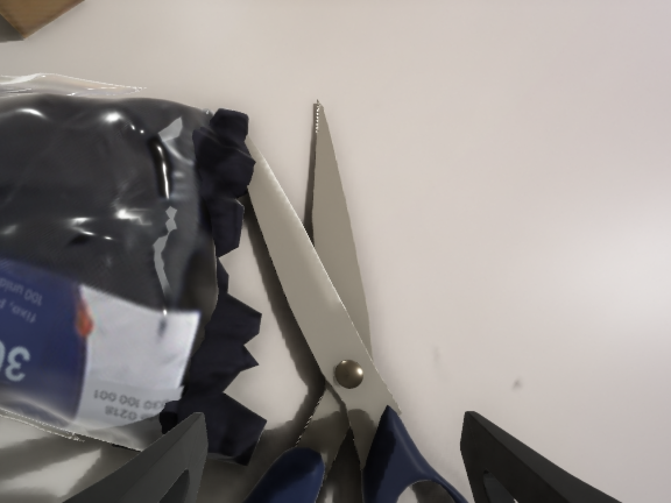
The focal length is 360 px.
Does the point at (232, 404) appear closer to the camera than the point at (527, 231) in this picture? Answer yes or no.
yes
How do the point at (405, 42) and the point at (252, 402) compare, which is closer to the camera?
point at (252, 402)
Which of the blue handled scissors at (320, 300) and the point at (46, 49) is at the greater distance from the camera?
point at (46, 49)
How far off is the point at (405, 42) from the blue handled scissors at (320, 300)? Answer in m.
0.137
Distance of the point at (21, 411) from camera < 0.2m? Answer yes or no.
yes
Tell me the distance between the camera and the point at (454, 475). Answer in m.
0.139
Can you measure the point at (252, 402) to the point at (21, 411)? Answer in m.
0.084
